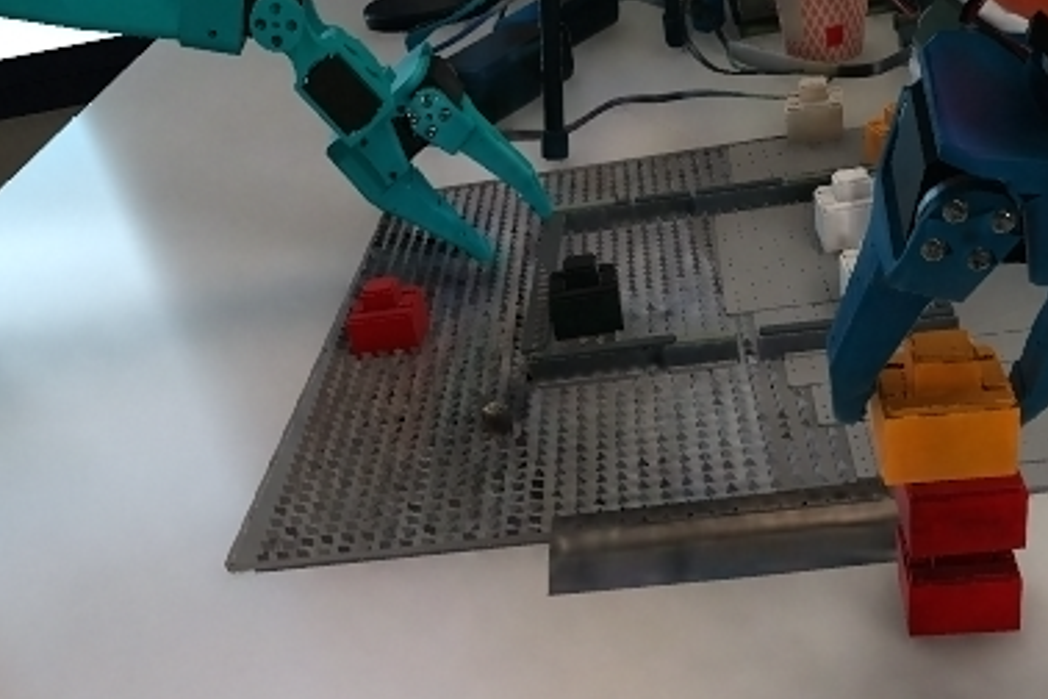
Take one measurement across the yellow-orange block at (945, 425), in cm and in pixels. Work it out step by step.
Actual span: about 3.8 cm
Edge pixels: (938, 330), (950, 479)
Apparent span = sqrt((950 - 938)^2 + (479 - 330)^2) = 149 px
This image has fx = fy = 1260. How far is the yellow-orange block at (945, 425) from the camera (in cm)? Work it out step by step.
Distance = focal length * actual span / apparent span = 1260 * 3.8 / 149 = 32.1 cm
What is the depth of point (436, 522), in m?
0.478
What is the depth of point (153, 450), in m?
0.574
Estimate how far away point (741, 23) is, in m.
0.931
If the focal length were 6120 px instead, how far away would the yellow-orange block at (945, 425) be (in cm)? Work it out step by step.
Distance = focal length * actual span / apparent span = 6120 * 3.8 / 149 = 156.1 cm
